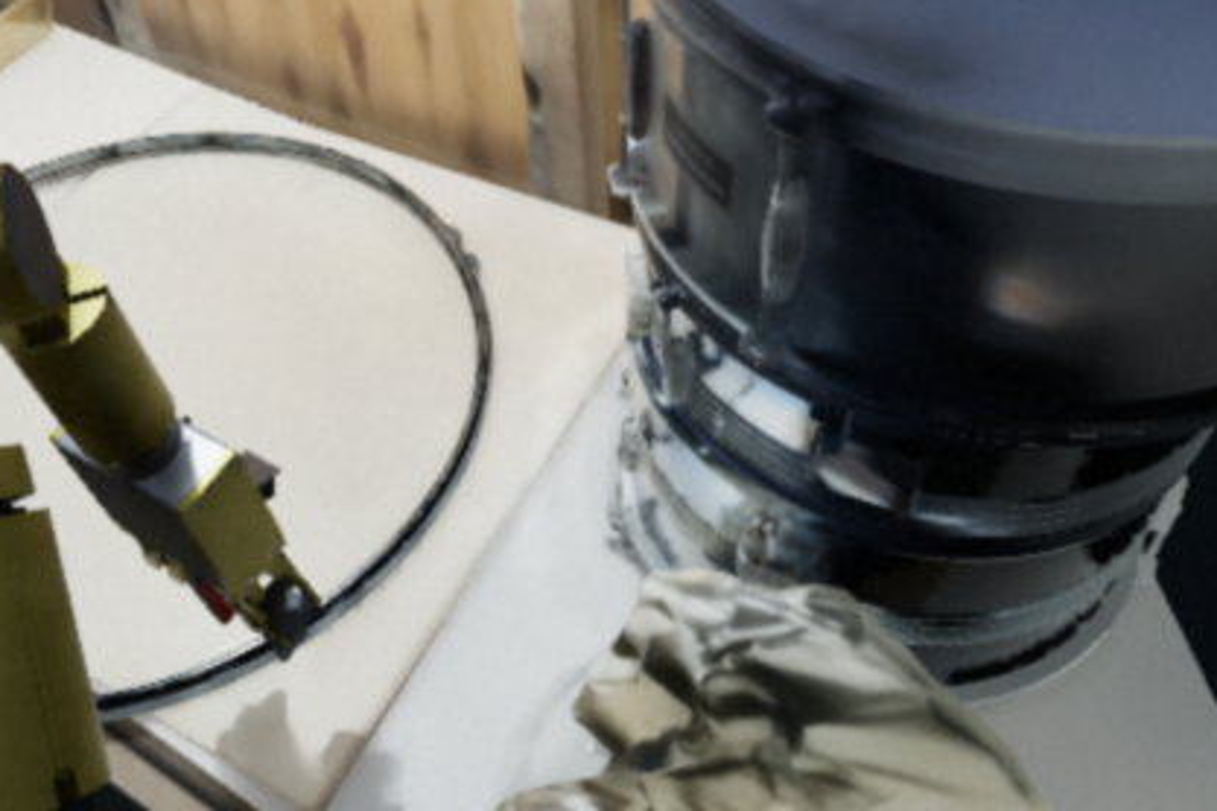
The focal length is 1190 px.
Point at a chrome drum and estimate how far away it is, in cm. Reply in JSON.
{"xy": [949, 622], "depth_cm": 68.3}
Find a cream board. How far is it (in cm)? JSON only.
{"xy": [299, 757], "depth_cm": 75.8}
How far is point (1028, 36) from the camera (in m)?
0.471
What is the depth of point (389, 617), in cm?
82.3
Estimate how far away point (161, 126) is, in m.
1.233
